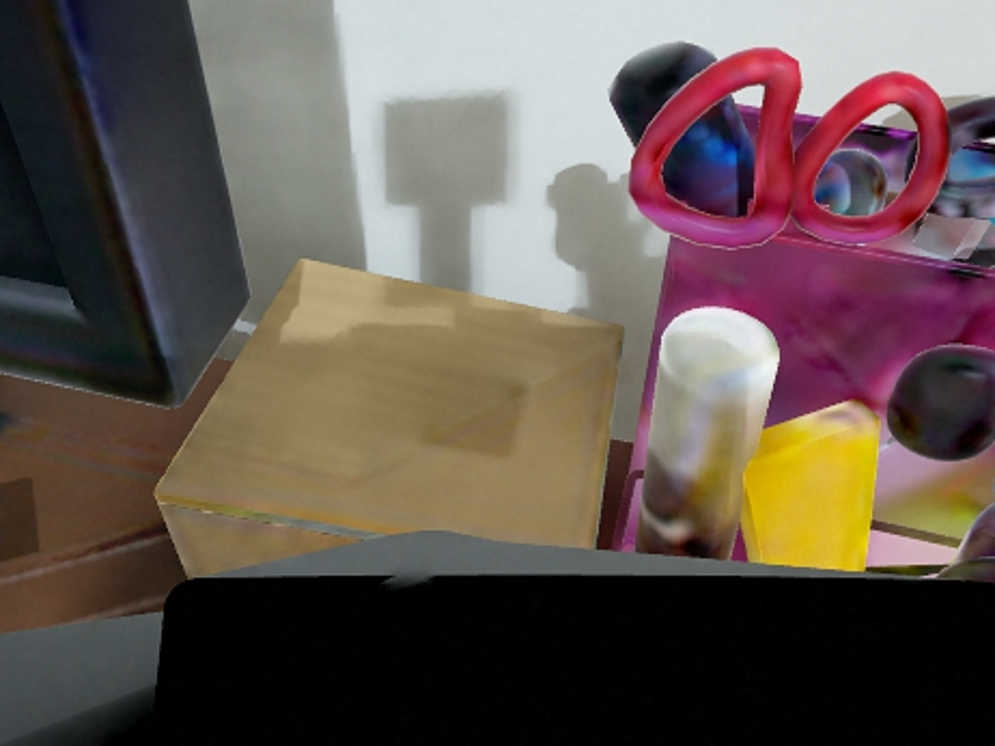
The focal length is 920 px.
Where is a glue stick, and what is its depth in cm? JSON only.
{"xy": [692, 440], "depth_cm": 15.7}
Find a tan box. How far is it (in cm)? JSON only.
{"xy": [433, 380], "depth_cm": 20.0}
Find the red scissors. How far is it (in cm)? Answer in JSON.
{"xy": [782, 85], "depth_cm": 14.2}
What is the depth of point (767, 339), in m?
0.155
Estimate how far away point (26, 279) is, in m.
0.146
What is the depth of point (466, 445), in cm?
18.7
